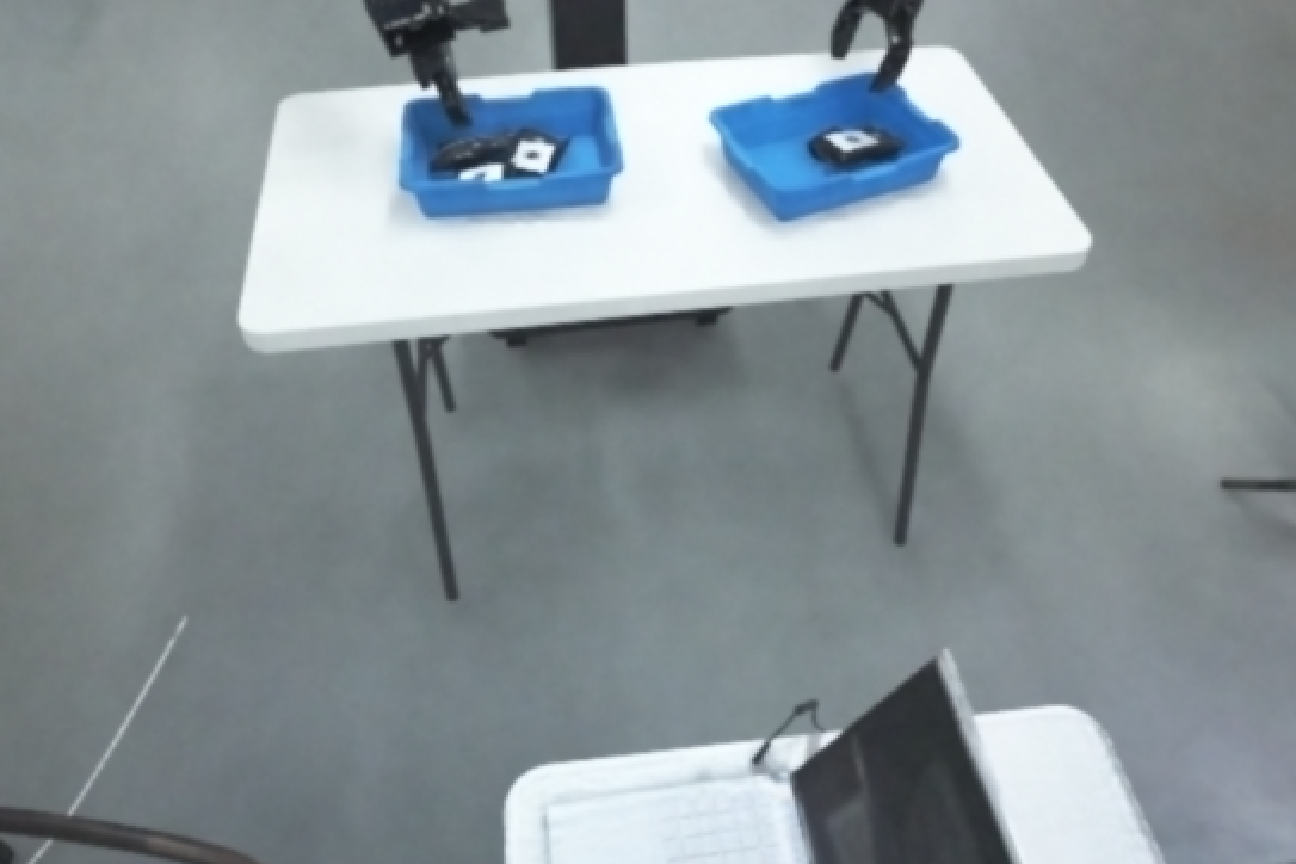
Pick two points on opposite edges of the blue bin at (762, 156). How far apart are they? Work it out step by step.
True size: about 31.6 cm
Edge pixels: (734, 169), (928, 115)
Size in the image = sqrt((928 - 734)^2 + (169 - 115)^2) = 201 px
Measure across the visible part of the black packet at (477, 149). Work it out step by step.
True size: about 12.7 cm
Edge pixels: (434, 158), (514, 143)
Size in the image = sqrt((514 - 434)^2 + (158 - 143)^2) = 81 px
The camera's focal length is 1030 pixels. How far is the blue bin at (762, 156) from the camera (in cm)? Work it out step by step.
Distance = focal length * true size / size in the image = 1030 * 31.6 / 201 = 161.9 cm
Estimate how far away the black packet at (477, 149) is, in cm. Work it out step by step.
Distance = focal length * true size / size in the image = 1030 * 12.7 / 81 = 161.5 cm
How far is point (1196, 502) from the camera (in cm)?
211.8
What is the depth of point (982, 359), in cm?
240.4
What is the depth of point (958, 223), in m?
1.51
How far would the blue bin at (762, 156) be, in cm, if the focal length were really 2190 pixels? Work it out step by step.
Distance = focal length * true size / size in the image = 2190 * 31.6 / 201 = 344.3 cm
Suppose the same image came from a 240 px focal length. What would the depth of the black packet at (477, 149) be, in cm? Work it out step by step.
Distance = focal length * true size / size in the image = 240 * 12.7 / 81 = 37.6 cm
